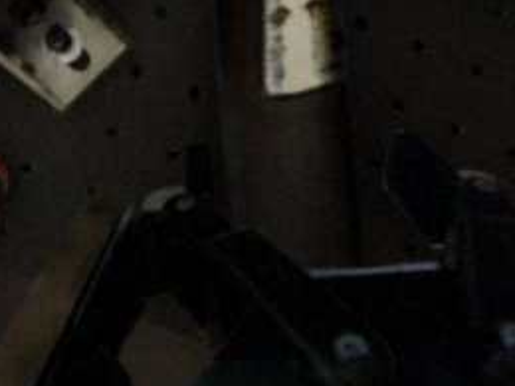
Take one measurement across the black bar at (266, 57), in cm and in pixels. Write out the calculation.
Physical size ≈ 4.3 cm
Edges: (217, 61), (344, 51)
Size in the image = √((344 - 217)² + (61 - 51)²) = 127 px
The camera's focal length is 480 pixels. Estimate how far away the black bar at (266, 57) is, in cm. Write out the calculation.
Depth = focal length × physical size / size in the image = 480 × 4.3 / 127 = 16.3 cm
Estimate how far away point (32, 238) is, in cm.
18.3
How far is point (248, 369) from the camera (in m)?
0.077
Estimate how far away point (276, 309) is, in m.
0.079
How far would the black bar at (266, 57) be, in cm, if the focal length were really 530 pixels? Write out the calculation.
Depth = focal length × physical size / size in the image = 530 × 4.3 / 127 = 17.9 cm
